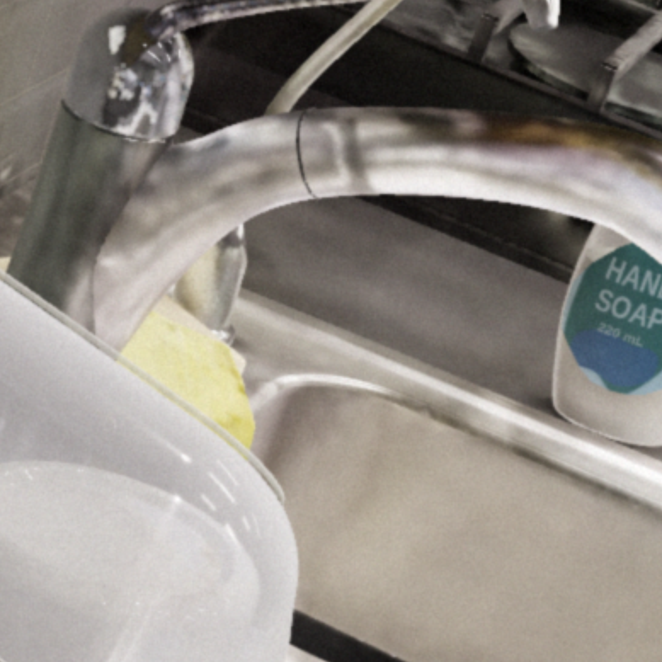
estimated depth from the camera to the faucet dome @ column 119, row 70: 1.22 m
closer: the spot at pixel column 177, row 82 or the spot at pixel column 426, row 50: the spot at pixel column 177, row 82
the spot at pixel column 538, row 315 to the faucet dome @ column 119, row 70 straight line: 0.47 m
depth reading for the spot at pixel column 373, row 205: 1.73 m
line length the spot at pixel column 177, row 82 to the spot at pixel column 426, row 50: 0.48 m
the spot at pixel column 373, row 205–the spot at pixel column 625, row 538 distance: 0.29 m
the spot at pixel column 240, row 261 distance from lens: 1.48 m
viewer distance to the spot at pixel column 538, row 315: 1.65 m
